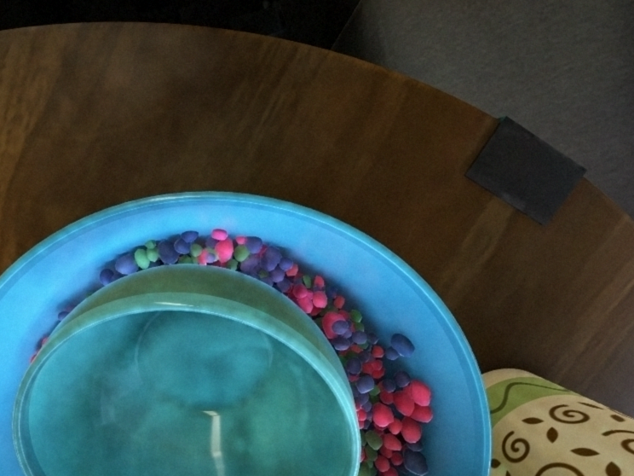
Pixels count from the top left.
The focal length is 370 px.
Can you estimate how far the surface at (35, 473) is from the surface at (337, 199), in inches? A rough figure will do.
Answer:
Around 6in, point to point.
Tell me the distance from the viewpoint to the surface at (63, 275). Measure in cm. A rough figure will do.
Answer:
The camera is 10cm from the surface at (63, 275).
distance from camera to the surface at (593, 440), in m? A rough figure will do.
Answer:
It's roughly 0.14m from the lens.
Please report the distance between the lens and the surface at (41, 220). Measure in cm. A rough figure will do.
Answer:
The depth is 15cm.
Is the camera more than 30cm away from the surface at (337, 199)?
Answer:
No
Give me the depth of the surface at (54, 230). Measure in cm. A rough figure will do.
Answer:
Roughly 15cm.
